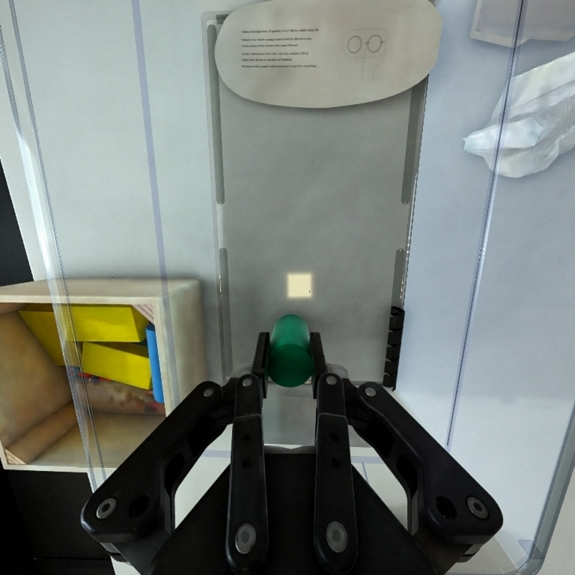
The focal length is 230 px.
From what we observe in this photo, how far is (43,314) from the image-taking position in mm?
175

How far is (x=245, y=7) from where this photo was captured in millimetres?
154

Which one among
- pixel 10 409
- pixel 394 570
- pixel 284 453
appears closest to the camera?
pixel 394 570

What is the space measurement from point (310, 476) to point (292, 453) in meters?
0.010

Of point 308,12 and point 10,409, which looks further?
point 10,409

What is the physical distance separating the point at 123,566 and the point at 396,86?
54.6 centimetres

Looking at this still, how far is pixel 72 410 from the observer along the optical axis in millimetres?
213

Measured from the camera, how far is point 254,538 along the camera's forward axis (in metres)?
0.065

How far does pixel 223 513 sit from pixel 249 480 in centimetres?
1.2

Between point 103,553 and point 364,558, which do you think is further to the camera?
point 103,553

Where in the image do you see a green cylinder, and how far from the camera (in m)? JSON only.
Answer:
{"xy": [284, 367], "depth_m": 0.145}

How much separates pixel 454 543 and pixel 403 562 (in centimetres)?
2.0

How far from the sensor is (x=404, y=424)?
9.8 cm

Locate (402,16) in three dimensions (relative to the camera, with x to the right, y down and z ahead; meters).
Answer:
(0.071, -0.168, 0.145)

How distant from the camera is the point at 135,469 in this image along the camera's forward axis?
84mm

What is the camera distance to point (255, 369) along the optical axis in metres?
0.127

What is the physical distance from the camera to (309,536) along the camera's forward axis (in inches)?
2.77

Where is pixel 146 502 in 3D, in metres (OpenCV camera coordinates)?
(-0.047, 0.072, 0.078)
